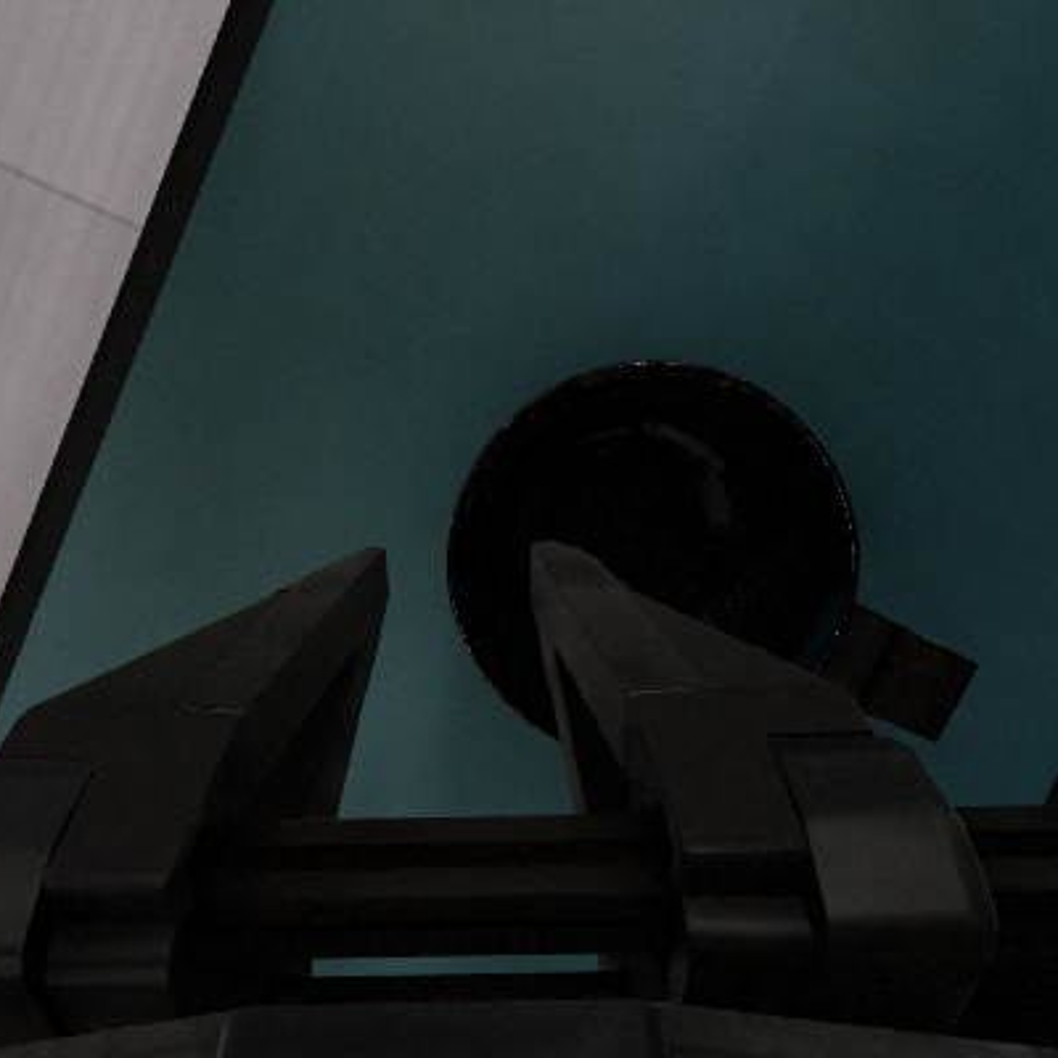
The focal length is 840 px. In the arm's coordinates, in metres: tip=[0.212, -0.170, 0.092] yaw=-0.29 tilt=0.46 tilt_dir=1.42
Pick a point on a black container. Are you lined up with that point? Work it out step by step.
Black container: at (800, 580)
Where the gripper would land: (473, 544)
Offset right in the image ≈ 0.068 m
Offset up in the image ≈ -0.006 m
Image right, in the arm's axes = (cos(yaw), sin(yaw)) = (cos(-0.29), sin(-0.29)) = (0.958, -0.286)
Image up, in the arm's axes = (-sin(yaw), cos(yaw)) = (0.286, 0.958)
Move = offset right × image right + offset up × image up = 0.068 × (0.958, -0.286) + (-0.006) × (0.286, 0.958) = (0.063, -0.025) m
New position = tip + move = (0.212, -0.170) + (0.063, -0.025) = (0.275, -0.195) m
Length of the move = √(0.063² + (-0.025)²) = 0.068 m
Lined up (within 0.02 m)? 0.068 ≥ 0.02, so no
